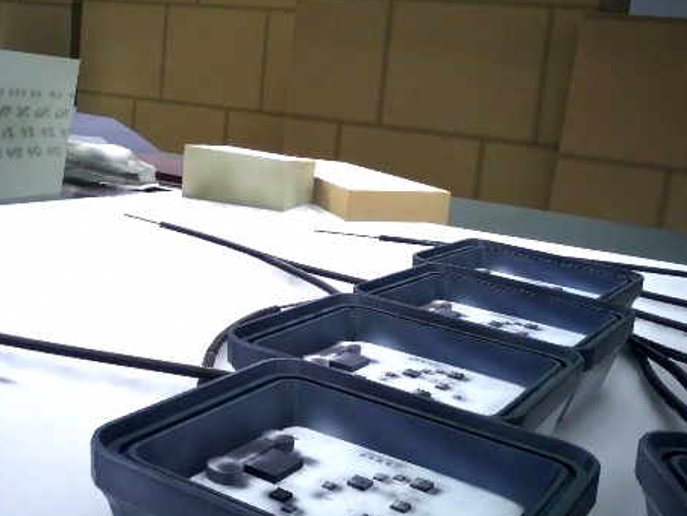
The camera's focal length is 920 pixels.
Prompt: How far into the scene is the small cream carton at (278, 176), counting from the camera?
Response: 95 centimetres

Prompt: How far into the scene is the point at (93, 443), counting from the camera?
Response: 24 centimetres

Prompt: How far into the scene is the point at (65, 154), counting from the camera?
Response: 102 centimetres

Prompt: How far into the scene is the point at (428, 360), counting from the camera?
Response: 41 centimetres

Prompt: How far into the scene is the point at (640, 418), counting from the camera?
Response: 44 centimetres

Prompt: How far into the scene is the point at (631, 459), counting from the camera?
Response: 39 centimetres

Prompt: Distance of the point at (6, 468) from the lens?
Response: 32 centimetres

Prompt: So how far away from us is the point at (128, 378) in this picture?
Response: 42 centimetres

